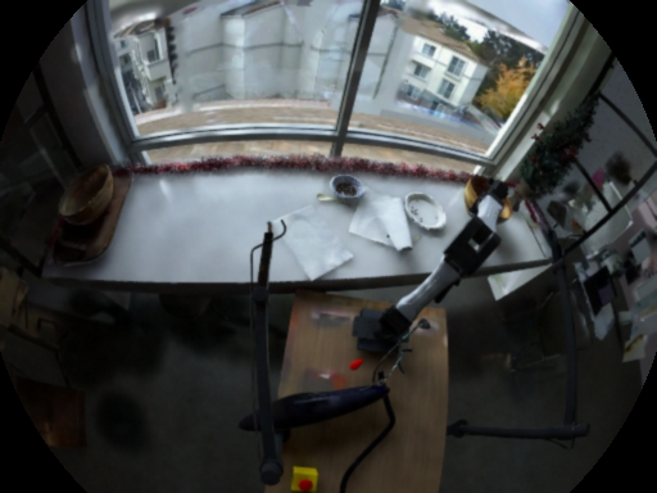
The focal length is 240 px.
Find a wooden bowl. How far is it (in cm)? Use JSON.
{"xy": [86, 197], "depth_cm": 75.1}
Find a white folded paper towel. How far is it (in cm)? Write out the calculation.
Location: (381, 212)
Edge pixels: (356, 208), (409, 227)
Apparent span = sqrt((409 - 356)^2 + (227 - 208)^2) = 56 px
Real span ≈ 22.9 cm
Distance from the camera = focal length * real span / apparent span = 240 * 22.9 / 56 = 98.1 cm
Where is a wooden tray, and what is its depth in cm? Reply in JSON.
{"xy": [85, 248], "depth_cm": 63.9}
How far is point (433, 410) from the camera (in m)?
0.634
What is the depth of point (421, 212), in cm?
103.2
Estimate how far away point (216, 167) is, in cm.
95.8
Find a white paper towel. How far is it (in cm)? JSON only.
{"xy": [322, 254], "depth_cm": 83.0}
